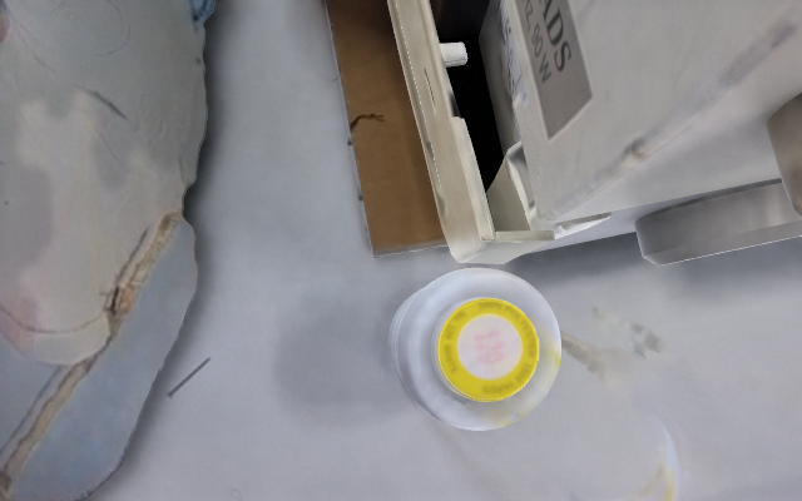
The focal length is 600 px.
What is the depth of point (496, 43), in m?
0.232
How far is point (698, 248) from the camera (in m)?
0.186
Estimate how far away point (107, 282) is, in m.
0.248
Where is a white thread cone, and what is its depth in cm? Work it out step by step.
Position in the image: (504, 356)
Endpoints: (410, 394), (547, 303)
Apparent span = √((547 − 410)² + (394 − 303)²) = 164 px
True span ≈ 4.6 cm
Depth = focal length × true span / apparent span = 600 × 4.6 / 164 = 16.8 cm
